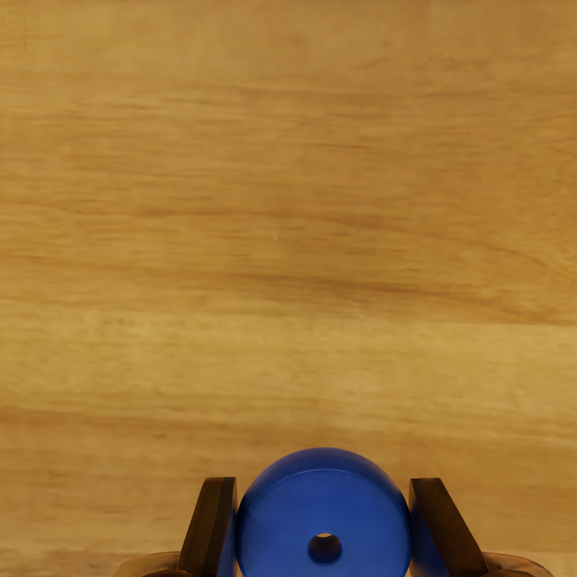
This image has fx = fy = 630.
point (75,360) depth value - 201 millimetres
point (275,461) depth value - 136 millimetres
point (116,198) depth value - 194 millimetres
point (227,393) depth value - 202 millimetres
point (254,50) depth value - 188 millimetres
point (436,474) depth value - 205 millimetres
